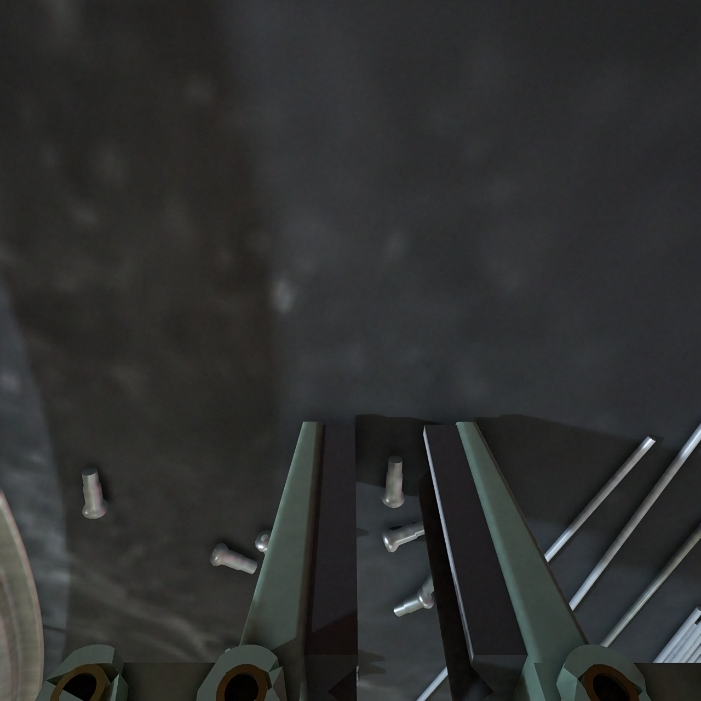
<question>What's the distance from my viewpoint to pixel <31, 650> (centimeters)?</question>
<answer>Approx. 14.7 centimeters</answer>
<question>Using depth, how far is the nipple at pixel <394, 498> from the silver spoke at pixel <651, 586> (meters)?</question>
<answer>Approx. 0.093 meters</answer>
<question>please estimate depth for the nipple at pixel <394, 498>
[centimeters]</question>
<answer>Approx. 11.9 centimeters</answer>
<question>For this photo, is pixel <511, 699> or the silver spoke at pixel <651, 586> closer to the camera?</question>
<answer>Pixel <511, 699></answer>
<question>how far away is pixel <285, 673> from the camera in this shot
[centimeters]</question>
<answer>Approx. 6.0 centimeters</answer>
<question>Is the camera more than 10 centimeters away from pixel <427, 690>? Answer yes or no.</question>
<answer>Yes</answer>
